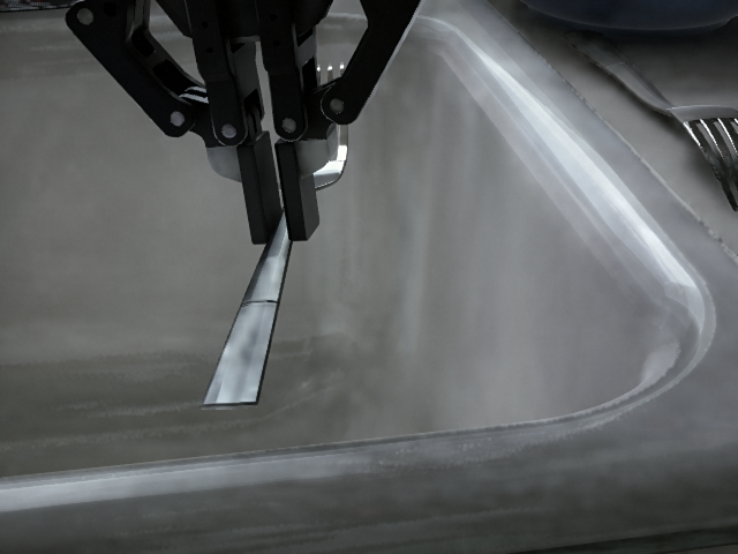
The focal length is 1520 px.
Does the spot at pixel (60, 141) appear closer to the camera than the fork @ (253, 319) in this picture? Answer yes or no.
No
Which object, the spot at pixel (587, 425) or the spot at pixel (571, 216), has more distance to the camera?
The spot at pixel (571, 216)
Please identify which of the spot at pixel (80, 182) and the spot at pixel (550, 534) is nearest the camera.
The spot at pixel (550, 534)
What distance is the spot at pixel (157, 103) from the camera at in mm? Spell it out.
Five hundred forty millimetres
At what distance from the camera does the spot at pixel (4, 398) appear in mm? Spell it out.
Seven hundred forty-eight millimetres
